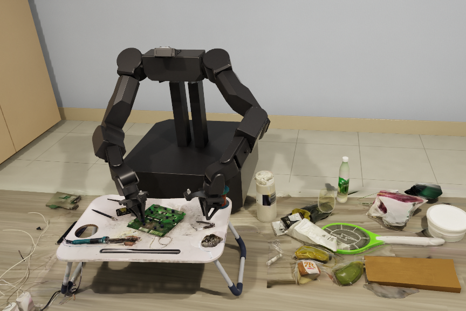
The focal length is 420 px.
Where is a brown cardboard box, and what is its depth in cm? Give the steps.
Location: (383, 268)
Edge pixels: (366, 271), (457, 276)
Size in pixels = sqrt((457 - 366)^2 + (276 - 271)^2) = 91 px
True size ≈ 35.1 cm
Depth = focal length * true size / size in pixels = 420 * 35.1 / 91 = 162.0 cm
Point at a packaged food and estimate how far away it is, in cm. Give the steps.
Location: (315, 268)
Edge pixels: (292, 275), (322, 266)
Size in pixels = sqrt((322 - 292)^2 + (275 - 266)^2) = 31 px
True size ≈ 12.7 cm
Depth = focal length * true size / size in pixels = 420 * 12.7 / 31 = 172.1 cm
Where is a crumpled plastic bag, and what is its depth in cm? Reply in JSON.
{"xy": [389, 205], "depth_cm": 194.7}
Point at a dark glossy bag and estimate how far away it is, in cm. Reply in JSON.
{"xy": [423, 189], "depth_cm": 207.2}
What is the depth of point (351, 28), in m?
2.56
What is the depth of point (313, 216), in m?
2.04
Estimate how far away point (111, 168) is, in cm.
161.3
